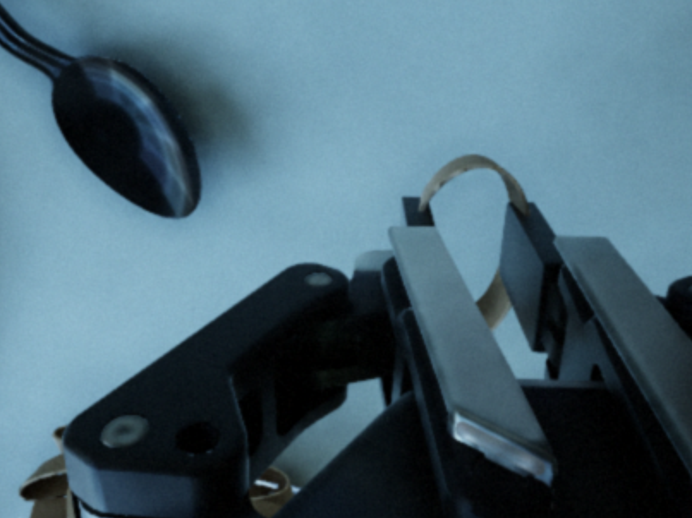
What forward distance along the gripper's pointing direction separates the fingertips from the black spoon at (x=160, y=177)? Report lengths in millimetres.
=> 34
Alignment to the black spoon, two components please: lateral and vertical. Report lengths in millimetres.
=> left by 92, up by 3
